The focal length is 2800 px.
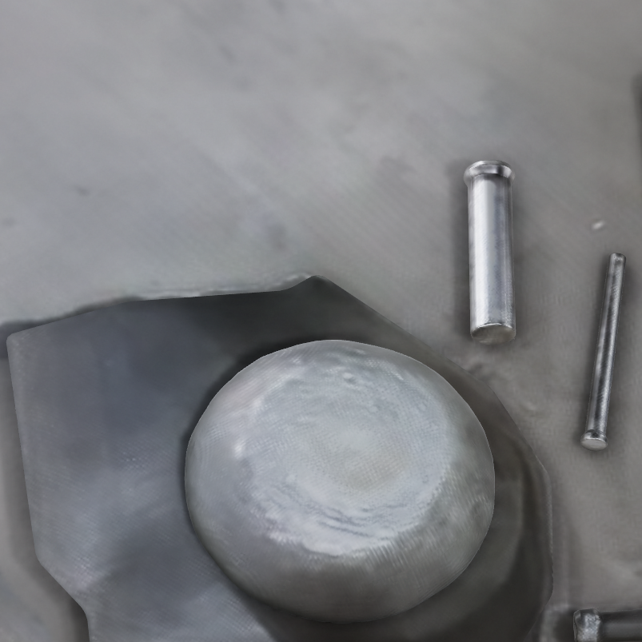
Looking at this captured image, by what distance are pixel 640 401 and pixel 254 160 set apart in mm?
271

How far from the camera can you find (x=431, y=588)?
4.887 ft

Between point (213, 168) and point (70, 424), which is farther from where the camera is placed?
point (213, 168)

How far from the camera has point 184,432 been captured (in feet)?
5.052

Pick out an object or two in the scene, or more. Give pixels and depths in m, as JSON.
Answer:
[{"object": "grey metal dome", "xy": [405, 508], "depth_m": 1.482}, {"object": "thin metal rod", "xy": [607, 344], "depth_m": 1.593}, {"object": "short silver cylinder", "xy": [496, 273], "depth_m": 1.596}]

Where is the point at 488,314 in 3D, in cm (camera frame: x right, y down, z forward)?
(9.5, -0.4, 158.4)

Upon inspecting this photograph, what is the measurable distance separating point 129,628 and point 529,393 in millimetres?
274

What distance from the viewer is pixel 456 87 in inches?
66.62

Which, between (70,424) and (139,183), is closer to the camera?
(70,424)

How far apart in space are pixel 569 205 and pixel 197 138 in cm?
22.4

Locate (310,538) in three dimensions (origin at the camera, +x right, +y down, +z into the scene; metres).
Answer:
(-0.005, 0.114, 1.472)

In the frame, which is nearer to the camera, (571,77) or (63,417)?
(63,417)

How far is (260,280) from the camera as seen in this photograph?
162.0cm

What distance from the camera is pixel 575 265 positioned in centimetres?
163.2

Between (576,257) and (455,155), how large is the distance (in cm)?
9.8

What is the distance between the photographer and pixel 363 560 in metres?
1.472

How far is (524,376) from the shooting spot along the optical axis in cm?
159.4

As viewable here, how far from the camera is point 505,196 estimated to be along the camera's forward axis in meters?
1.624
